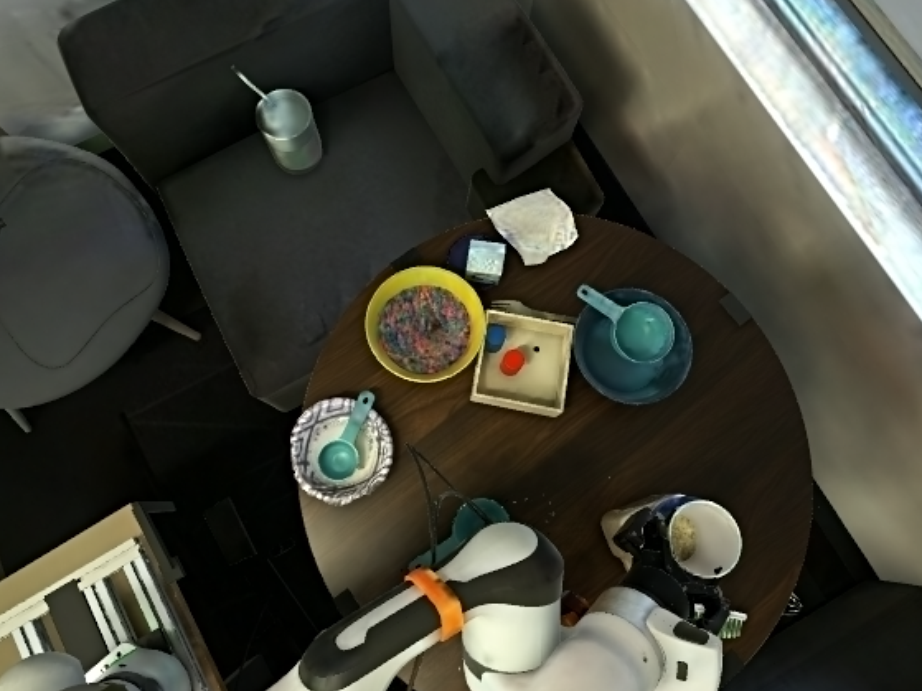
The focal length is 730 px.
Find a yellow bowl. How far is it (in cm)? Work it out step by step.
Position in the image: (423, 279)
Opposite edges: (366, 324), (484, 324)
Span in pixels = 484 − 366 = 118 px
Physical span ≈ 17.6 cm
Distance from the camera = focal length × physical span ÷ span in pixels = 730 × 17.6 ÷ 118 = 108.9 cm
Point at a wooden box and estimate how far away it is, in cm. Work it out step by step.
Position in the image: (526, 390)
Opposite edges: (515, 408), (532, 316)
Span in pixels = √((532 − 515)² + (408 − 316)²) = 94 px
Physical span ≈ 13.9 cm
Distance from the camera = focal length × physical span ÷ span in pixels = 730 × 13.9 ÷ 94 = 107.9 cm
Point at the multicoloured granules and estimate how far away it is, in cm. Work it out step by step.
Position in the image: (431, 325)
Opposite edges: (377, 329), (469, 329)
Span in pixels = 469 − 377 = 92 px
Physical span ≈ 14.0 cm
Distance from the camera = focal length × physical span ÷ span in pixels = 730 × 14.0 ÷ 92 = 111.1 cm
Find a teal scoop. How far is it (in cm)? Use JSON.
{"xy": [337, 464], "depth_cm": 108.5}
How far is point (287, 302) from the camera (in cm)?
189.3
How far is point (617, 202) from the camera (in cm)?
230.3
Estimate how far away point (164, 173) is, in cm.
196.9
